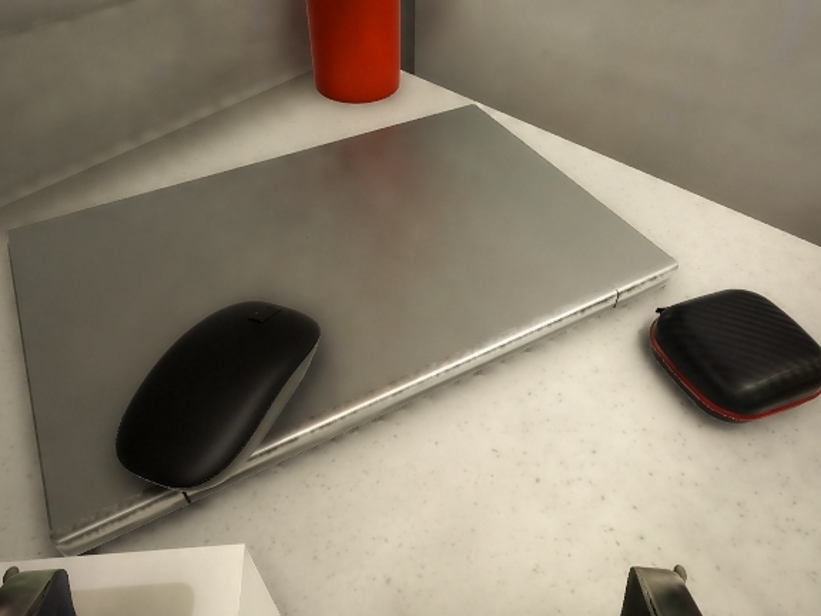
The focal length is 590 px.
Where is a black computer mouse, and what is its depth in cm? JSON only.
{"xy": [227, 401], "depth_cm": 25.4}
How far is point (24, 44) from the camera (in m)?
0.392
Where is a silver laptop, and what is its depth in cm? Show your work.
Pixel: (362, 250)
Edge pixels: (30, 398), (547, 161)
Size in the image = √((547 − 30)² + (398 − 161)²) = 569 px
True size ≈ 35.5 cm
Depth = focal length × true size ÷ size in the image = 590 × 35.5 ÷ 569 = 36.8 cm
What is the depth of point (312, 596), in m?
0.248
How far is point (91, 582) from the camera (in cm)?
16.5
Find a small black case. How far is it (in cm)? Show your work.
Pixel: (749, 361)
Edge pixels: (668, 375), (809, 335)
Size in the image = √((809 − 668)² + (375 − 335)²) = 147 px
True size ≈ 7.3 cm
Depth = focal length × true size ÷ size in the image = 590 × 7.3 ÷ 147 = 29.3 cm
